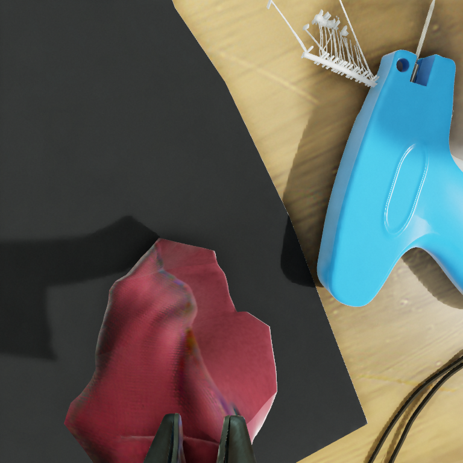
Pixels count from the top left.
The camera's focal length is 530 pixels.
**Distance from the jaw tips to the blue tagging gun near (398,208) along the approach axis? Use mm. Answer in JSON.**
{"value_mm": 112}

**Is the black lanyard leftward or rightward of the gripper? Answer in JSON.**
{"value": "right"}

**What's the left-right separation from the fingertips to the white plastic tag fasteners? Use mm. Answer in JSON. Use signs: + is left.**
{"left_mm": -54}

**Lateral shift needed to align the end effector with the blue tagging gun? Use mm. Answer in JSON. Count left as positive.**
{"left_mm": -74}

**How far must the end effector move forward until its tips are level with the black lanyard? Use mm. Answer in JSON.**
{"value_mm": 79}

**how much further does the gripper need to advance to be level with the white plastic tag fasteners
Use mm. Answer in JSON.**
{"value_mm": 140}

